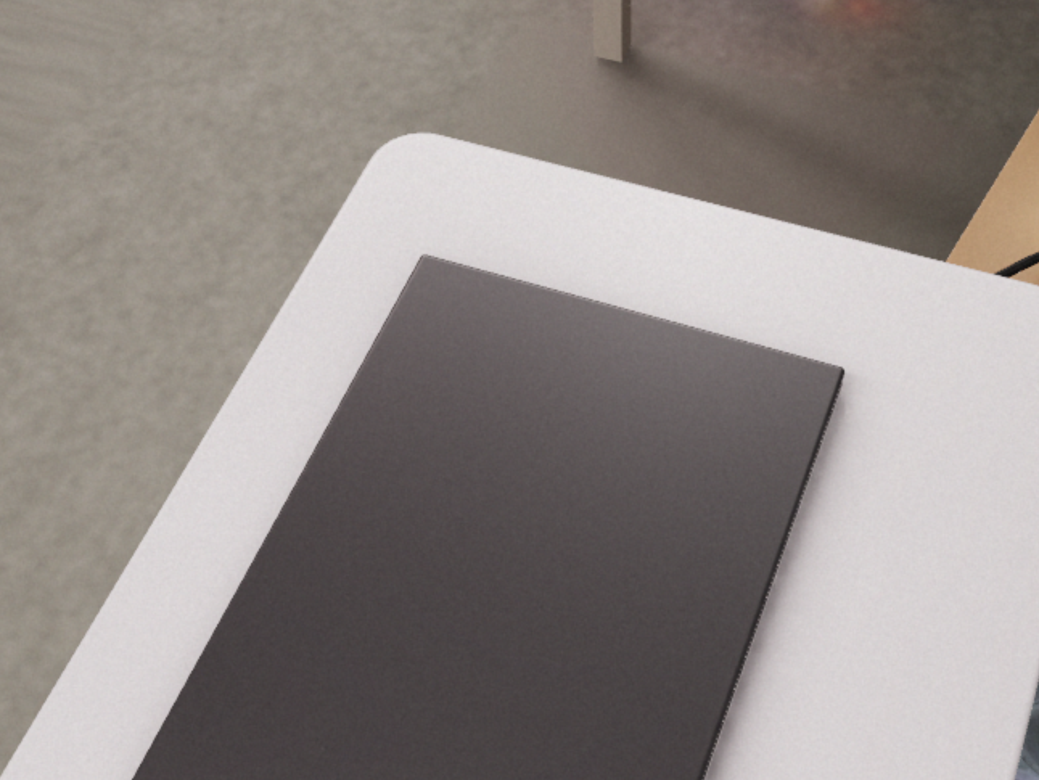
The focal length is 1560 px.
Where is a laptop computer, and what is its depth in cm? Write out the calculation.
Position in the image: (407, 592)
Edge pixels: (276, 517), (739, 679)
Span in pixels = sqrt((739 - 276)^2 + (679 - 517)^2) = 491 px
Physical span ≈ 22.9 cm
Distance from the camera = focal length * physical span / span in pixels = 1560 * 22.9 / 491 = 72.8 cm
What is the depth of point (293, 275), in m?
1.907
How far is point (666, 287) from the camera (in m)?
0.827
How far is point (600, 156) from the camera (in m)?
1.992
